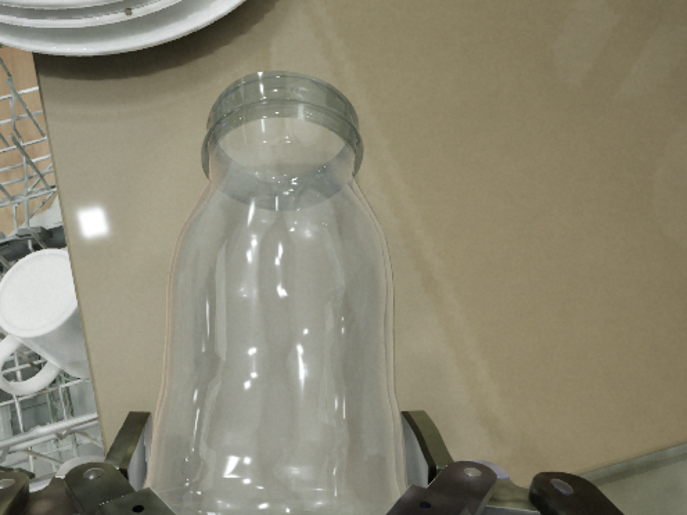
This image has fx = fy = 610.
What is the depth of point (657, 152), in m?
0.265
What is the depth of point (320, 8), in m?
0.303
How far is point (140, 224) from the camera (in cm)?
26.0
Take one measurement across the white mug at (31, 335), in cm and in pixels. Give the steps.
Physical span ~ 11.6 cm
Edge pixels: (19, 261), (41, 388)
Span in pixels = sqrt((41 - 19)**2 + (388 - 261)**2) = 129 px
